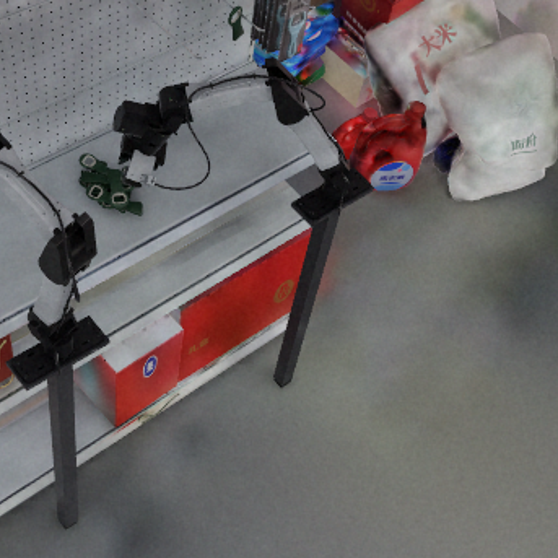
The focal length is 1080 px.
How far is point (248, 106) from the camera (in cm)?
283.9
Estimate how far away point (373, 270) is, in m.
3.743
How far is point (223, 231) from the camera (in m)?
2.977
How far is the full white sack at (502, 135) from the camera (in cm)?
395.8
